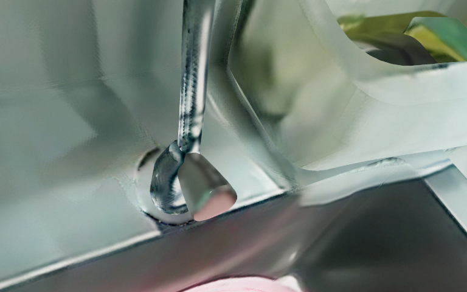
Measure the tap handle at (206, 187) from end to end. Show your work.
Actual size ≈ 4.3 cm
Edge pixels: (192, 152), (218, 215)
Size in the image = √((218 − 192)² + (215 − 152)²) = 68 px
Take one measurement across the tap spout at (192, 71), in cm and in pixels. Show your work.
Actual size ≈ 1.5 cm
Edge pixels: (180, 71), (208, 73)
Size in the image = √((208 − 180)² + (73 − 71)²) = 28 px
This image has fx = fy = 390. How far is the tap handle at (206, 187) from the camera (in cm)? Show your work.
Distance = focal length × actual size / size in the image = 390 × 4.3 / 68 = 24.7 cm
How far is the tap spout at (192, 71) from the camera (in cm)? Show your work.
Distance = focal length × actual size / size in the image = 390 × 1.5 / 28 = 20.9 cm
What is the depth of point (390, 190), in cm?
40.4
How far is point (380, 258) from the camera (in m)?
0.439
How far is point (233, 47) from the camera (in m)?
0.355
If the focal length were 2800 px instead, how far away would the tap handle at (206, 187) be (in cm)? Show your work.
Distance = focal length × actual size / size in the image = 2800 × 4.3 / 68 = 177.1 cm
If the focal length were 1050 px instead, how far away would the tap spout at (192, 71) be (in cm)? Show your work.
Distance = focal length × actual size / size in the image = 1050 × 1.5 / 28 = 56.2 cm
